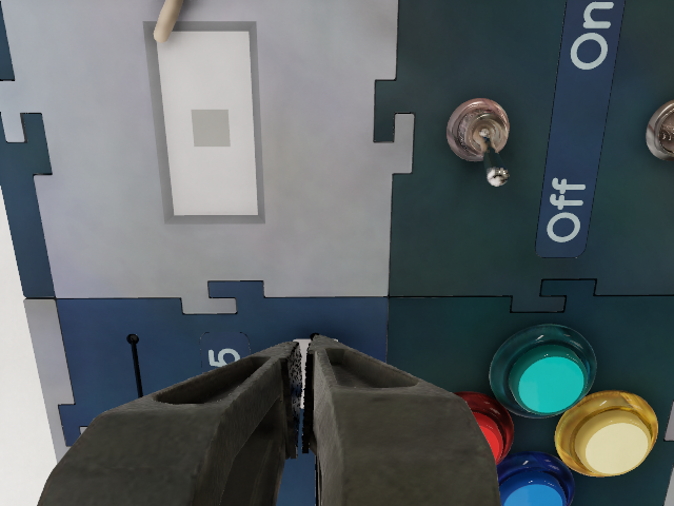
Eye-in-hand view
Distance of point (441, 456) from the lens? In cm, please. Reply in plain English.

The depth is 6.9 cm.

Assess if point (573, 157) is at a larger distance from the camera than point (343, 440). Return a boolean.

True

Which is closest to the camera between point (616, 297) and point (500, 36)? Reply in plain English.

Point (500, 36), I think.

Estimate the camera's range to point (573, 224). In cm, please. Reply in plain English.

About 16.2 cm.

